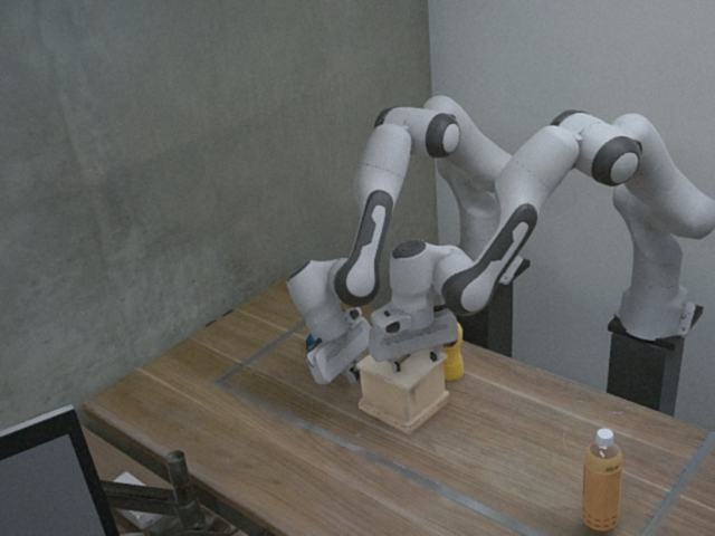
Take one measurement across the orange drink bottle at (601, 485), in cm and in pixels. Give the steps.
Real span ≈ 6.5 cm
Opposite edges: (583, 485), (620, 486)
Span in pixels = √((620 − 583)² + (486 − 485)²) = 37 px
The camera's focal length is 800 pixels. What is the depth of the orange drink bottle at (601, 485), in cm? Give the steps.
Depth = focal length × real span / span in pixels = 800 × 6.5 / 37 = 140.5 cm
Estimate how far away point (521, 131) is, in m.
2.63
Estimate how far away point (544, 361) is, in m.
2.99
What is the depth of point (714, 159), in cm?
227.1
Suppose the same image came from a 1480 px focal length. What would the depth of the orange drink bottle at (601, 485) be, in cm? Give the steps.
Depth = focal length × real span / span in pixels = 1480 × 6.5 / 37 = 260.0 cm
